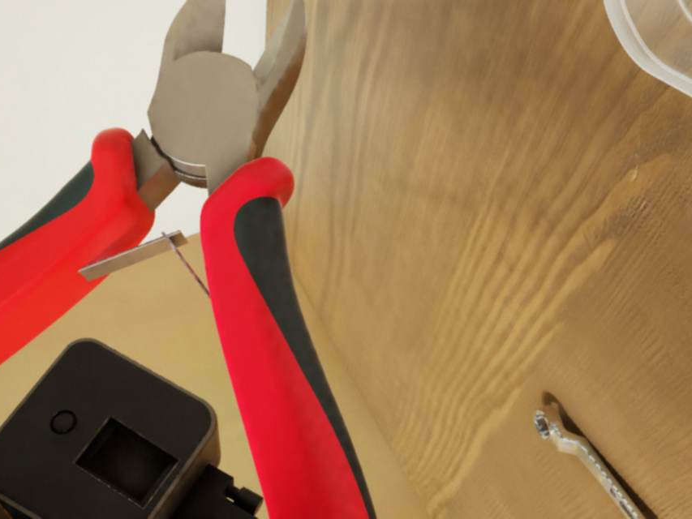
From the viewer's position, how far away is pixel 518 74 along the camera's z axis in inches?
17.01

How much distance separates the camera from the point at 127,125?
748 millimetres

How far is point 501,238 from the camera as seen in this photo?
19.78 inches

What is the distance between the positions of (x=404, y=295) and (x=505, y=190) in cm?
19.6

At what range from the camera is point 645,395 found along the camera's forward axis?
43.0 centimetres

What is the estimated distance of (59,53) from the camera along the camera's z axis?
65.5 centimetres

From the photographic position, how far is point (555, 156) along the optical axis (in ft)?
1.406

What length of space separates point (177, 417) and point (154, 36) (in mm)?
519

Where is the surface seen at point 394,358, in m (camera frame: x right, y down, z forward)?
(0.038, 0.076, 0.728)

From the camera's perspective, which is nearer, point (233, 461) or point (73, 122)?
point (73, 122)

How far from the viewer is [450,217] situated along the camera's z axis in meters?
0.550

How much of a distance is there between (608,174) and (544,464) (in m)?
0.220

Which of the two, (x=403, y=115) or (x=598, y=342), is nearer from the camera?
(x=598, y=342)

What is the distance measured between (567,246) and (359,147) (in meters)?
0.228

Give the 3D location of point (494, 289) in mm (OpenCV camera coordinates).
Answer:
(84, 17, 532)

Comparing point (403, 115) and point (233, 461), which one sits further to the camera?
point (233, 461)

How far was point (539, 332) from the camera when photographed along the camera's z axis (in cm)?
50.1

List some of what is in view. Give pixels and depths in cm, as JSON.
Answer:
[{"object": "silver wrench", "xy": [553, 425], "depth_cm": 49.9}, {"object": "red handled pliers", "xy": [220, 113], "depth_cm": 11.8}]
